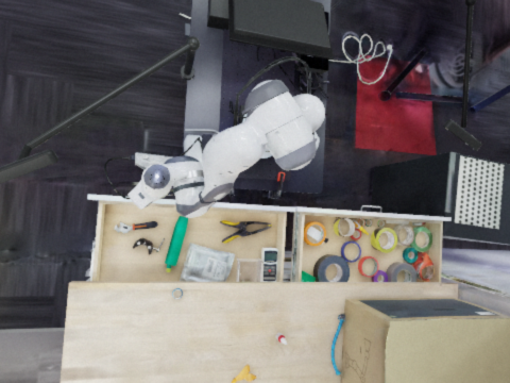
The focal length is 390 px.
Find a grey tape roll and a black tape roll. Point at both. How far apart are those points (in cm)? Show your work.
Grey tape roll: pixel (400, 266), depth: about 180.4 cm
Black tape roll: pixel (339, 278), depth: about 171.4 cm
Difference in the image plane: about 29.2 cm
Depth difference = 180.4 - 171.4 = 9.0 cm
Distance = sqrt(difference in the image plane^2 + depth difference^2) = sqrt(29.2^2 + 9.0^2) = 30.6 cm
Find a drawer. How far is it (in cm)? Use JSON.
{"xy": [119, 252], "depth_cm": 148.9}
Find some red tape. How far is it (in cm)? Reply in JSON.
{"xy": [424, 261], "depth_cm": 183.4}
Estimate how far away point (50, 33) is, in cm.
209.8
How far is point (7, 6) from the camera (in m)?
2.042
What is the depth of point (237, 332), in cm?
146.1
